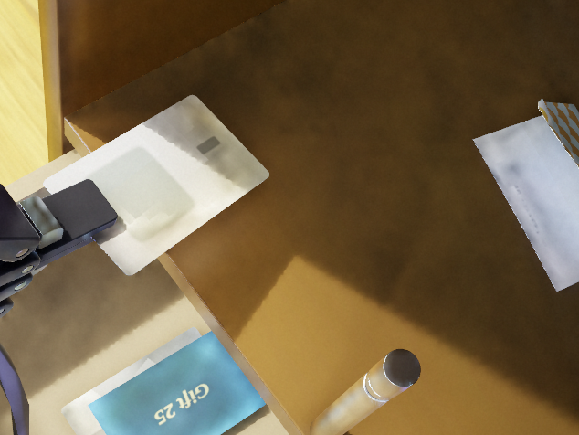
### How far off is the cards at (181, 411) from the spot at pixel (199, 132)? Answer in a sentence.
The vector from the spot at pixel (199, 132) to the cards at (181, 411) has a length of 17.7 cm.

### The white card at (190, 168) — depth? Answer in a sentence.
The depth of the white card at (190, 168) is 43.3 cm.

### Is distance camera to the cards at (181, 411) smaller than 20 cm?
no

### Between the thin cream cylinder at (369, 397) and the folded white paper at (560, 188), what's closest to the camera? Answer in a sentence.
Measured from the camera, the closer of the thin cream cylinder at (369, 397) and the folded white paper at (560, 188) is the thin cream cylinder.

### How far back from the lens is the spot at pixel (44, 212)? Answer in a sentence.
Along the camera's viewing axis, the spot at pixel (44, 212) is 37.7 cm out.

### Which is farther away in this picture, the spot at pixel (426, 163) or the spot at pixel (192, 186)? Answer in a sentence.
Of the spot at pixel (426, 163) and the spot at pixel (192, 186), the camera is farther from the spot at pixel (426, 163).

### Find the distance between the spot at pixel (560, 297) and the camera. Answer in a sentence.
Relative to the camera, the spot at pixel (560, 297) sits at a depth of 48.6 cm.

